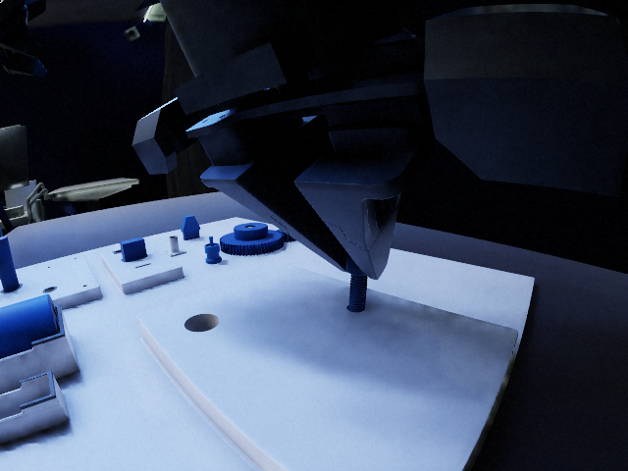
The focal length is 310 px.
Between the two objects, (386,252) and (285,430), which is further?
(386,252)

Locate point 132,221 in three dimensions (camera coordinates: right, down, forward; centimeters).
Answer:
(-32.1, -2.5, 48.4)

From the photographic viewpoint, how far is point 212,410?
0.08m

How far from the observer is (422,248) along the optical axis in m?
0.29

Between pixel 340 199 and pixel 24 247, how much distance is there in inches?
20.52

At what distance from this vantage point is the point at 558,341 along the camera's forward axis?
124 mm

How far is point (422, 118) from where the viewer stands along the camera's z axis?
69mm

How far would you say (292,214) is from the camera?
11.6 cm

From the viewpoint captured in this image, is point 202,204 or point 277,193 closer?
point 277,193

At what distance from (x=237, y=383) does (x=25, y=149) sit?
1732mm

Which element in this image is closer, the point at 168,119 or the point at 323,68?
the point at 323,68

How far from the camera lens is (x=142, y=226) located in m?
0.44

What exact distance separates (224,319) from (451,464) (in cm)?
11.1

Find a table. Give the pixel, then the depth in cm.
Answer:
(114, 184), 150.3 cm

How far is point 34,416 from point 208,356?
0.251ft

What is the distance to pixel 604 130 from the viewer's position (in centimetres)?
2.8

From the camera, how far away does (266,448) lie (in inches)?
2.64

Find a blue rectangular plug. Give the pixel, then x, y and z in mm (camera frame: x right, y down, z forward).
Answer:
(137, 245), at (-150, 9, 233)

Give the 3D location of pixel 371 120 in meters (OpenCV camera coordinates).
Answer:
(0.015, -0.031, 0.077)
